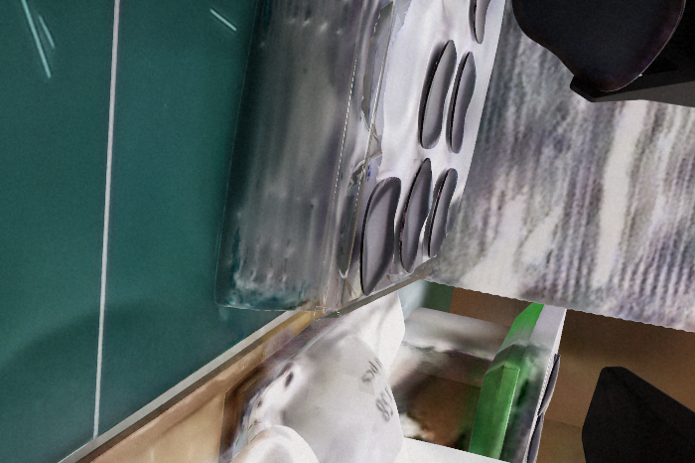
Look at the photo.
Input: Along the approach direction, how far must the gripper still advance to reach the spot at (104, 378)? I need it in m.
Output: 0.240 m
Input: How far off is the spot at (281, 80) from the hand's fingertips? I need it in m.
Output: 0.425 m
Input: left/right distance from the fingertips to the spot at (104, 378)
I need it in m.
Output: 0.088 m left
